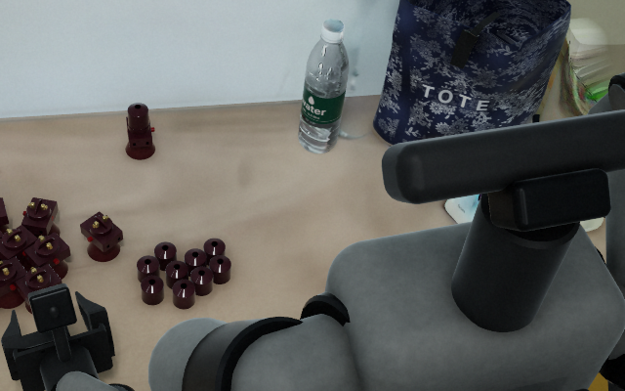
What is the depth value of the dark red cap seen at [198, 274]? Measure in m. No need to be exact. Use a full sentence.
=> The distance from the camera to the dark red cap seen at [198, 274] is 1.23m.
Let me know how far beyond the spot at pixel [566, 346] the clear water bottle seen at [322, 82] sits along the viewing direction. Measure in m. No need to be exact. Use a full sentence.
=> The range offset of the clear water bottle seen at [322, 82] beyond the spot at pixel [566, 346] is 0.68m.
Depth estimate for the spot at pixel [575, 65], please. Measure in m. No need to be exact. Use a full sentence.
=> Relative to the camera, the spot at pixel [575, 65] sits at a depth of 1.35m.
